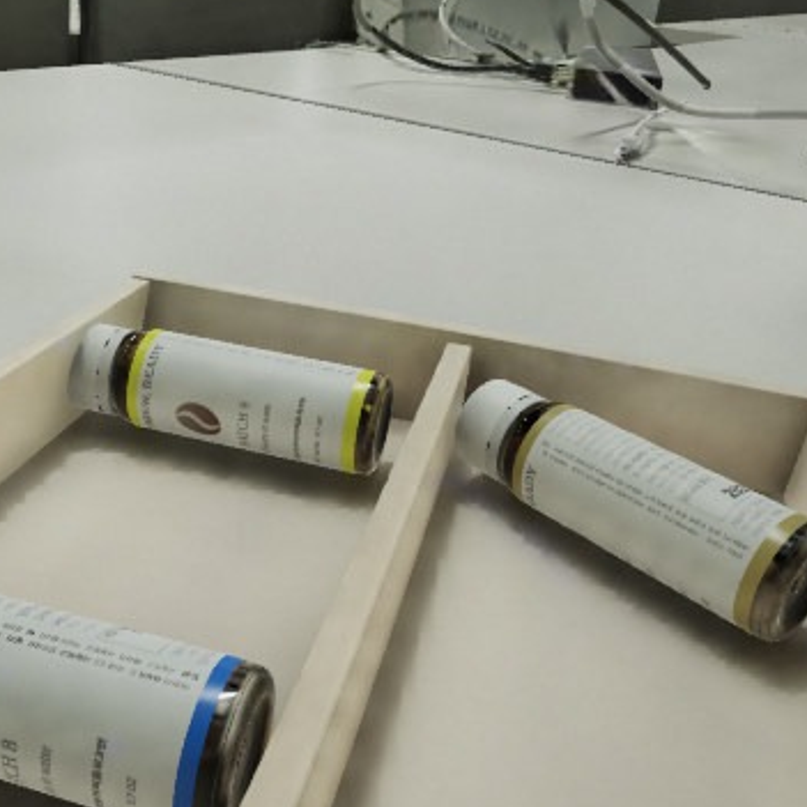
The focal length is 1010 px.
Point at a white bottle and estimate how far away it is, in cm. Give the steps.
Position in the image: (709, 529)
Endpoints: (632, 563), (684, 457)
Size in the image = √((684 - 632)² + (563 - 457)²) = 118 px
Actual size ≈ 2.3 cm
Distance = focal length · actual size / size in the image = 1010 · 2.3 / 118 = 19.7 cm
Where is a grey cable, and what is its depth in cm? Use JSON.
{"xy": [631, 72], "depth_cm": 61.4}
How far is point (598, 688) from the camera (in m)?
0.176
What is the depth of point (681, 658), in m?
0.185
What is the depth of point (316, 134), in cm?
63.2
